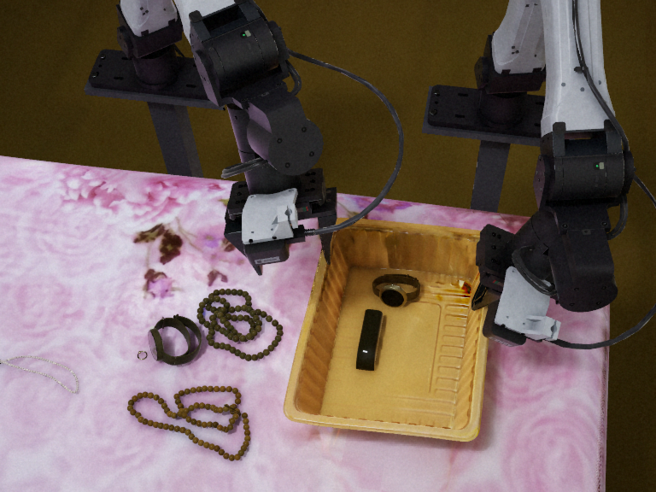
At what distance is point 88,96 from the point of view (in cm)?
215.4

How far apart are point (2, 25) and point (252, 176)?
5.150 feet

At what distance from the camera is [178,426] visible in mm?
1101

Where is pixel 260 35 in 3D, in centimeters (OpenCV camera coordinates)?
(-6.5, -20.4, 91.3)

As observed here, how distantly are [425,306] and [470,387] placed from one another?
0.512 feet

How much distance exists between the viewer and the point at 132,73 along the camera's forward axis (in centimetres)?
138.9

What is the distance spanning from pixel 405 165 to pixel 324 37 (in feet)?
1.450

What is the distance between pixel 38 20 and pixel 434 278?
1521 mm

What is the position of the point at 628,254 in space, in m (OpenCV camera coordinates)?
(0.599, 0.016, 1.884)

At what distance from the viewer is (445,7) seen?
7.626ft

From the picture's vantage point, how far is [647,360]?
174.2 cm

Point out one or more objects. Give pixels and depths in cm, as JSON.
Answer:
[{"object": "dark bead necklace", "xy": [221, 316], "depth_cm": 117.3}, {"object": "dark wristwatch", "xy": [157, 354], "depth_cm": 113.2}, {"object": "black curved bar", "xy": [366, 338], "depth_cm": 112.0}, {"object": "gold wristwatch", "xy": [392, 293], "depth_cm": 115.1}, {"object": "brown bead necklace", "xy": [214, 409], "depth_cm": 110.6}]

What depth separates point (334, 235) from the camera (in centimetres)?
116.7

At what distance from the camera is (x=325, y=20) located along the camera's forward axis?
7.548 ft

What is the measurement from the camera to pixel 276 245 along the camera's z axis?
93.9cm

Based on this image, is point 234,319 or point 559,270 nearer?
point 559,270

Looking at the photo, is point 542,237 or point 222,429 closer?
point 542,237

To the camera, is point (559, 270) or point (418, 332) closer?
point (559, 270)
